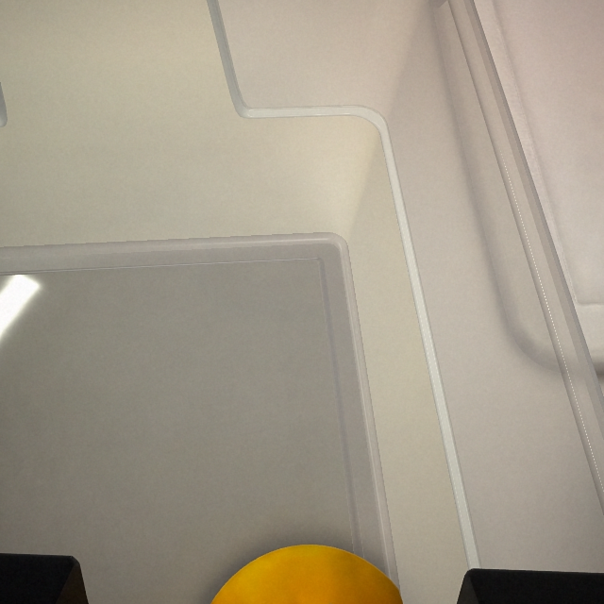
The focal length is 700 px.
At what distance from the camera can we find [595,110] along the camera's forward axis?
323mm

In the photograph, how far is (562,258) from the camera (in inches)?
10.83

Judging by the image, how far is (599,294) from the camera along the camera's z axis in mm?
274

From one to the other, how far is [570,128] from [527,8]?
82mm

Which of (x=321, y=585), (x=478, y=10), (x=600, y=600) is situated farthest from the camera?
(x=478, y=10)

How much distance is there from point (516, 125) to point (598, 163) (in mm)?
39

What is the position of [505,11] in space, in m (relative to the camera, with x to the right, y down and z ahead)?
(0.102, -0.146, 0.354)

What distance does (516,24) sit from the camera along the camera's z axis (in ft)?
1.149

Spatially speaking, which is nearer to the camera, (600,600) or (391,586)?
(600,600)

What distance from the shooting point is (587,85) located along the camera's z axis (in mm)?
331

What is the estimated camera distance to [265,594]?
0.199 m

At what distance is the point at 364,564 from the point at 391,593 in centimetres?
1.1

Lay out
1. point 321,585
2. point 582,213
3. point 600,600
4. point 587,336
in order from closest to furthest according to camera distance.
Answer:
point 600,600
point 321,585
point 587,336
point 582,213

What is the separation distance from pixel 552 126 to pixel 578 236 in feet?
0.196

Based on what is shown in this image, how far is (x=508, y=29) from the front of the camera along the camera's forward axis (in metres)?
0.348

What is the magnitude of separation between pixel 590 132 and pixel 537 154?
30 mm

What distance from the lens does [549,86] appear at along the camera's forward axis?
12.98 inches

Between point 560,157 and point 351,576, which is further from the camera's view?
point 560,157

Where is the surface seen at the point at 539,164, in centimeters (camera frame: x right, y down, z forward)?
(10.3, -6.0, 30.5)

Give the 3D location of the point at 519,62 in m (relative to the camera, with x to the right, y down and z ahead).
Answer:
(0.104, -0.114, 0.336)

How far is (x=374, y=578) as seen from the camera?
206mm

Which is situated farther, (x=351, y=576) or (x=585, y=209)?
(x=585, y=209)
